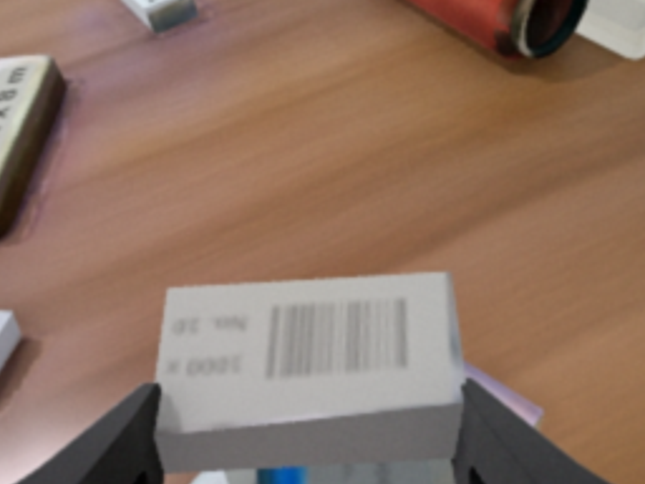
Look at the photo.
line length the surface at column 230, row 480 to the surface at column 233, row 437: 54 mm
distance between the surface at column 333, row 442 and the surface at column 485, row 462: 26 mm
the surface at column 333, row 442 range from camera: 108 mm
